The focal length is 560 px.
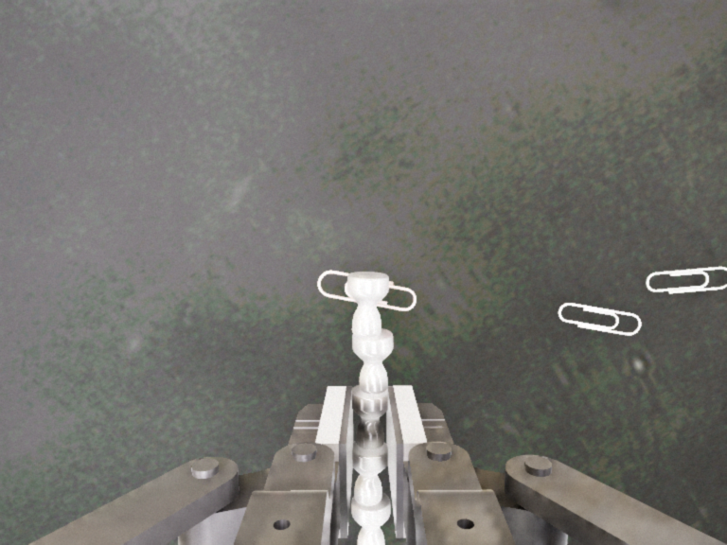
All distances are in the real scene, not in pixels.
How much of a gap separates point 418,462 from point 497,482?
1.6cm

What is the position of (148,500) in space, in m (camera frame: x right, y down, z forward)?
(-0.037, 0.039, 0.097)

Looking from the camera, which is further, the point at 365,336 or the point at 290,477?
the point at 365,336

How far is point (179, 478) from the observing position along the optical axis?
104 mm

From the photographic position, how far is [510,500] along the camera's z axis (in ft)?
0.34

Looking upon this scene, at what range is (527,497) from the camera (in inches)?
3.96

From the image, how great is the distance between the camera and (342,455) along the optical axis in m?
0.12

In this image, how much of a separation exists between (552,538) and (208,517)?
2.44 inches

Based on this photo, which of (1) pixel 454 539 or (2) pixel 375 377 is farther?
(2) pixel 375 377

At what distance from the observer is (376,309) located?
0.15 metres

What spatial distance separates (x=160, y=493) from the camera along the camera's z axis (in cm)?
9.9

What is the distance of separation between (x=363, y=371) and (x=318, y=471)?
4.6 centimetres

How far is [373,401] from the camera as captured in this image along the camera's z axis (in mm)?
148

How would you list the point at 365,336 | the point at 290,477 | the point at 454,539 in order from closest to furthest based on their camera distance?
the point at 454,539 → the point at 290,477 → the point at 365,336

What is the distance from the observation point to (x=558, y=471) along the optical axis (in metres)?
0.10

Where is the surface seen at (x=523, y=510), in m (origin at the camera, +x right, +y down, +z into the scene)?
(0.029, 0.043, 0.102)
